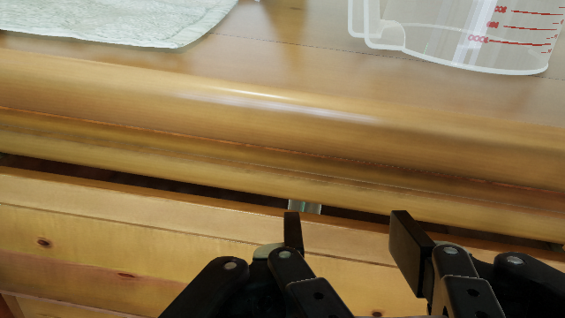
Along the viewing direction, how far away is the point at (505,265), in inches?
Depth: 4.4 in.
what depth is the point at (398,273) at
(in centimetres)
Looks like 25.8 cm.
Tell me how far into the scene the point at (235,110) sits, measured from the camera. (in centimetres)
Roughly 17.6 cm.
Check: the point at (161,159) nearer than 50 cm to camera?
yes
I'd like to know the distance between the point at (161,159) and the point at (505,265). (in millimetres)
~225 mm
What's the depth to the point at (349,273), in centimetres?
Somewhere near 26.5 cm.
